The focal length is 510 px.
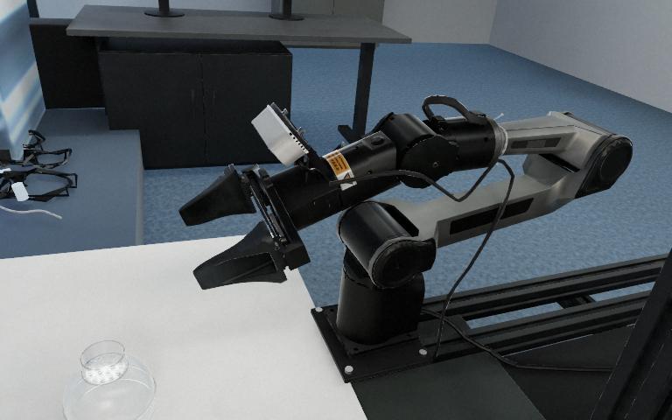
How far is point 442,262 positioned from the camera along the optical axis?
212.1 centimetres

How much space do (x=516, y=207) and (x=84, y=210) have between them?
1.614 m

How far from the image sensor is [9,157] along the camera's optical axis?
80.13 inches

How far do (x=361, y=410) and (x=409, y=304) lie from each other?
0.419 ft

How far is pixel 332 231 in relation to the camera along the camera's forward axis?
7.433ft

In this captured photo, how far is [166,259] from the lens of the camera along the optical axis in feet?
2.447

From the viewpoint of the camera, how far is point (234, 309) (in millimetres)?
661

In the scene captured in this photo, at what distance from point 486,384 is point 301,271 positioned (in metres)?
1.417

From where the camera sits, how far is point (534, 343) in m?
0.670

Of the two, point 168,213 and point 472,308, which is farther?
point 168,213

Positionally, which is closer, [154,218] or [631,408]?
[631,408]

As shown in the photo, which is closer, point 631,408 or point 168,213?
point 631,408

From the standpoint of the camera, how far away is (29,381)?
536mm

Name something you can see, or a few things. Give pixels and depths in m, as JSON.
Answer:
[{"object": "black wire", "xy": [479, 345], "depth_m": 0.623}]

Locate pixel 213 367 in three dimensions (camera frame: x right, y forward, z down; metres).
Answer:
(-0.139, 0.573, 0.178)

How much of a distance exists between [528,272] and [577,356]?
1525 millimetres

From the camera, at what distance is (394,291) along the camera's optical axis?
0.552 m

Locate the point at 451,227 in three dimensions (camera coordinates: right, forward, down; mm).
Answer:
(129, 561, 19)
